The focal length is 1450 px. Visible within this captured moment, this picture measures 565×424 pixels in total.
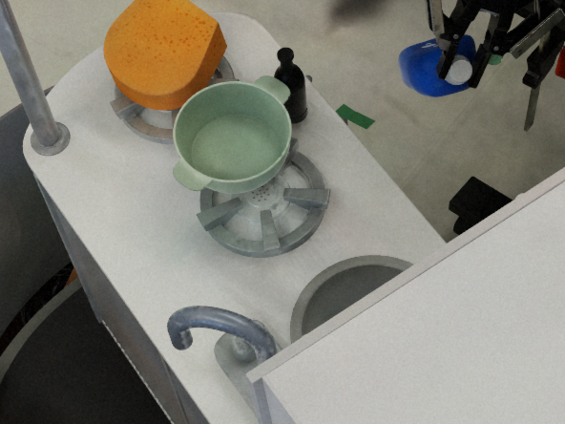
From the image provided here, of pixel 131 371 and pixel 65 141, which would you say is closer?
pixel 65 141

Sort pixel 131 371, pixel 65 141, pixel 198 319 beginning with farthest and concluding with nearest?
pixel 131 371 > pixel 65 141 > pixel 198 319

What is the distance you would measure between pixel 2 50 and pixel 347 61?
4.419ft

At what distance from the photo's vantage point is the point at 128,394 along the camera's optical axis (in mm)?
1897

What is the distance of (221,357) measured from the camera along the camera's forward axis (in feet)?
4.625

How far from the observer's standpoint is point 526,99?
2.619 meters

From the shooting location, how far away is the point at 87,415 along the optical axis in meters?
1.874

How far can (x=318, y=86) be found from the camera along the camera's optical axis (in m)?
2.666

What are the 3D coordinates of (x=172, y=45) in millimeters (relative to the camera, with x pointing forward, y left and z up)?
(1526, 116, 175)

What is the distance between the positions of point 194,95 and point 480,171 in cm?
115.4

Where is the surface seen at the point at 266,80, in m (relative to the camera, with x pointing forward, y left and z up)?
(1.489, 0.016, 0.134)

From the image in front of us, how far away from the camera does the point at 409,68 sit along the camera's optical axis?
1.378 metres

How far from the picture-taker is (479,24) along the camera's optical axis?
2.713 metres

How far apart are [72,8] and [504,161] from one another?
2.908ft

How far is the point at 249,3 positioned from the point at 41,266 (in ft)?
3.584

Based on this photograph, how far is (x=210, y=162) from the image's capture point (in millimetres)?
1491

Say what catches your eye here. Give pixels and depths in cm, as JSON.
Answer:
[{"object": "mint green container", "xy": [236, 121], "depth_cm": 151.4}, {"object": "orange block", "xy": [165, 35], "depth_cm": 153.0}, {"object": "tap spout", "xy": [181, 322], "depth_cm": 128.3}]

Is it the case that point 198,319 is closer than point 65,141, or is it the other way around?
point 198,319
